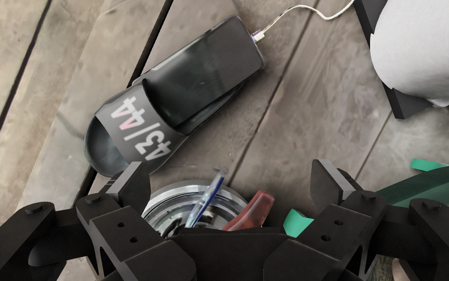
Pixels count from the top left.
Q1. In the left-right direction, how far is the spot at (286, 209) from the fingers?
[a] left by 83 millimetres
[b] right by 83 millimetres
A1. [b] right by 83 millimetres

Q2. How far are the fingers' ends from the white charging cable?
[a] 232 millimetres
[b] 154 millimetres
[c] 103 millimetres
A2. [a] 232 millimetres

Q3. Is the black phone at (220, 61) found on the right side of the jaws from the camera's view?
[a] No
[b] Yes
A3. [a] No

